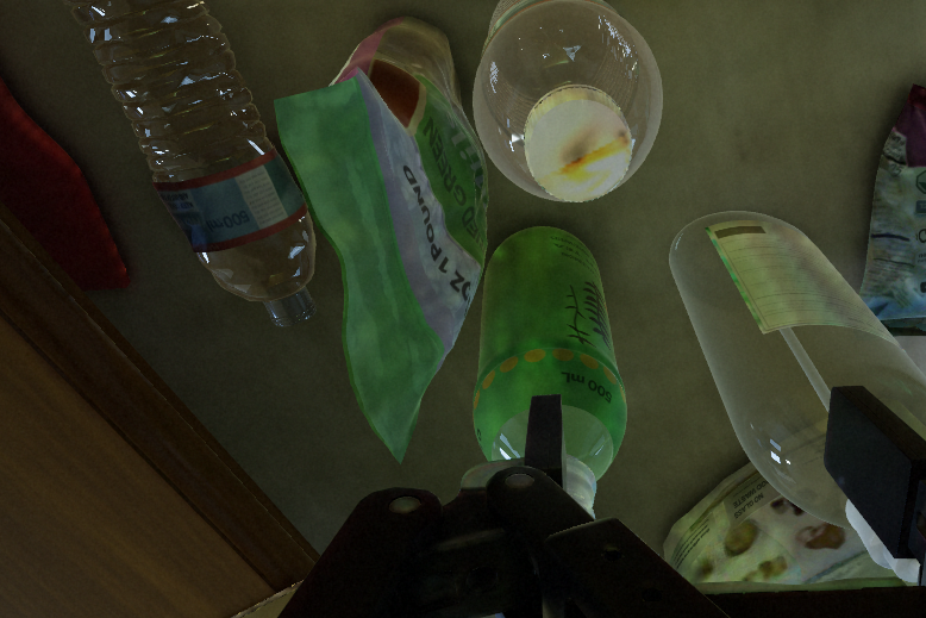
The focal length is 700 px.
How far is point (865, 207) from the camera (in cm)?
41.2
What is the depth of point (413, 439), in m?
0.484
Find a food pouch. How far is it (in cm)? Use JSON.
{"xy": [406, 224], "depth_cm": 22.4}
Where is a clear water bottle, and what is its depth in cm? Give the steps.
Position in the image: (225, 169)
Endpoints: (152, 176), (261, 122)
Size in pixels = sqrt((261 - 152)**2 + (176 - 122)**2) = 122 px
Actual size ~ 5.9 cm
Depth = focal length * actual size / size in pixels = 700 * 5.9 / 122 = 33.9 cm
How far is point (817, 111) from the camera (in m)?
0.380
